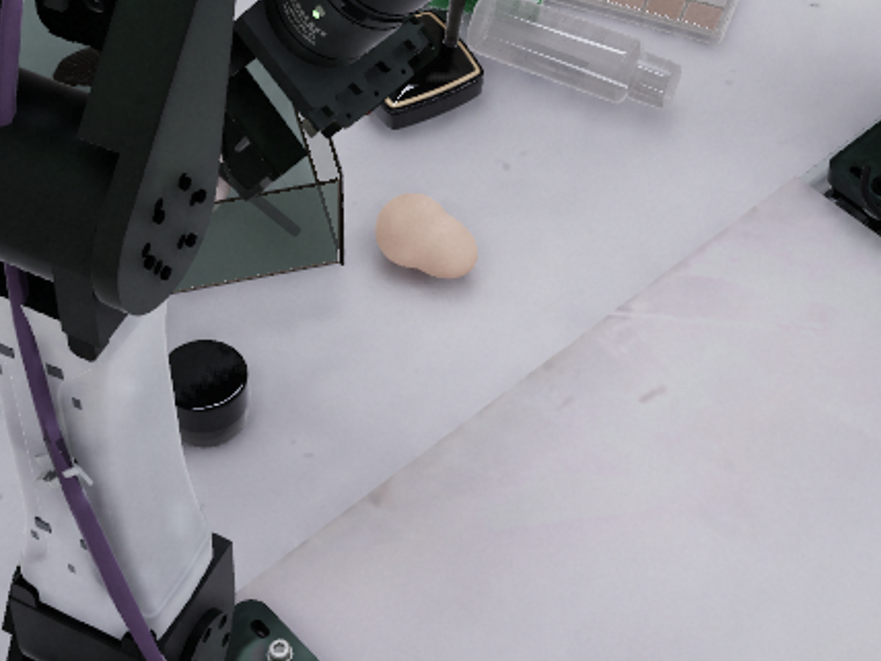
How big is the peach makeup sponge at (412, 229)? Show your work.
Physical size ≈ 5.8 cm
Opposite edges: (379, 213), (475, 261)
Size in pixels = √((475 − 379)² + (261 − 213)²) = 107 px
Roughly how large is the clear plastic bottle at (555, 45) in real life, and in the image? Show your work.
Physical size ≈ 10.0 cm
Opposite edges: (471, 15), (631, 72)
Size in pixels = √((631 − 471)² + (72 − 15)²) = 170 px
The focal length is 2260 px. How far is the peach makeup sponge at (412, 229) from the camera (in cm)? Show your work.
Depth = focal length × physical size ÷ size in pixels = 2260 × 5.8 ÷ 107 = 122.5 cm
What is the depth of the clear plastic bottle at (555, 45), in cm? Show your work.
Depth = focal length × physical size ÷ size in pixels = 2260 × 10.0 ÷ 170 = 132.9 cm
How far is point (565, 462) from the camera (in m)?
1.13
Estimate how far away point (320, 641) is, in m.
1.05
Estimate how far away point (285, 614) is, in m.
1.06
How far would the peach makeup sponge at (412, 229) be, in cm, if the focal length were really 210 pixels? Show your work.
Depth = focal length × physical size ÷ size in pixels = 210 × 5.8 ÷ 107 = 11.4 cm
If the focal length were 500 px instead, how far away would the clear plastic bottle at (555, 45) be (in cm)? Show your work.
Depth = focal length × physical size ÷ size in pixels = 500 × 10.0 ÷ 170 = 29.4 cm
